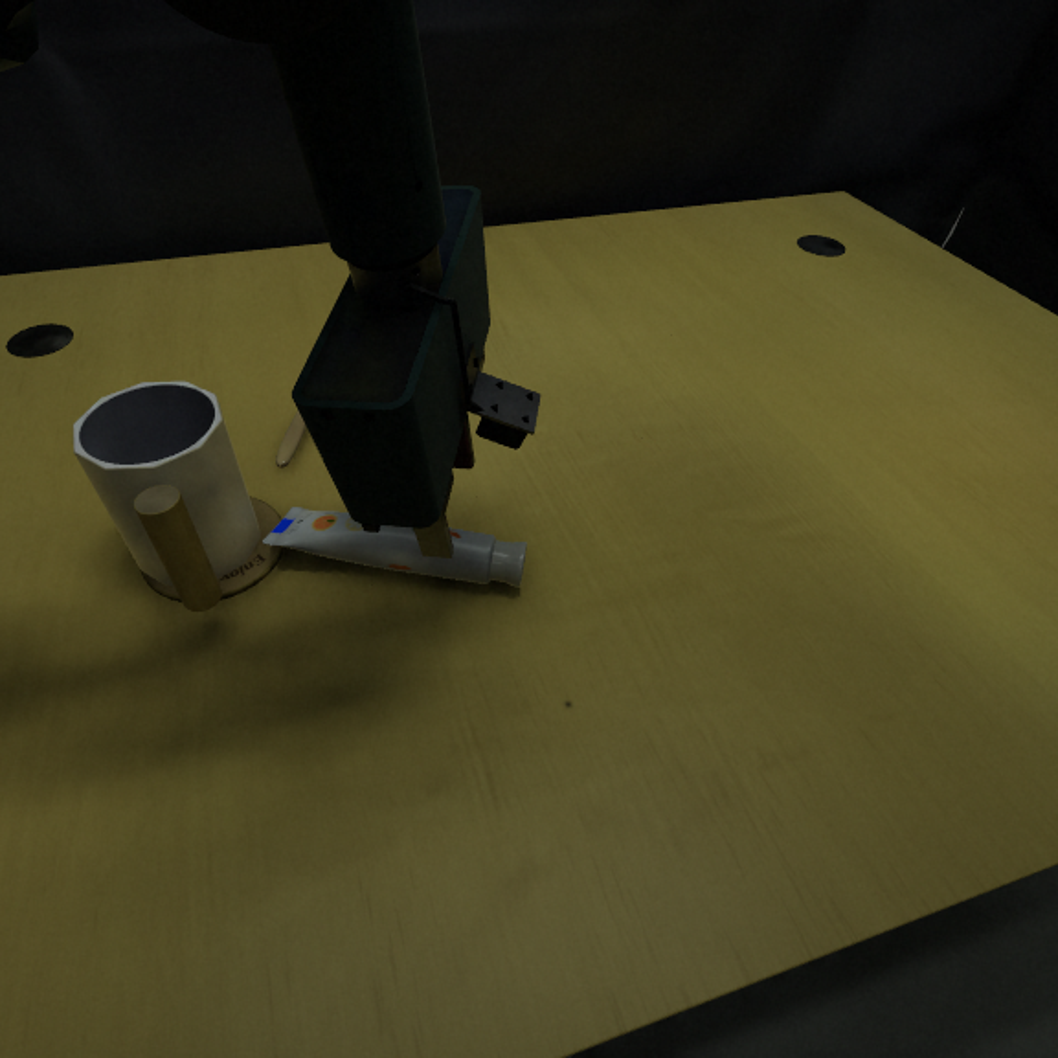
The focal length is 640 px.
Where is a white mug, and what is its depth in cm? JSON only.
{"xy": [155, 469], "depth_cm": 35.2}
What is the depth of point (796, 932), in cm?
30.6
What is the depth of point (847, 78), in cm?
91.4
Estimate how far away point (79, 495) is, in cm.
48.9
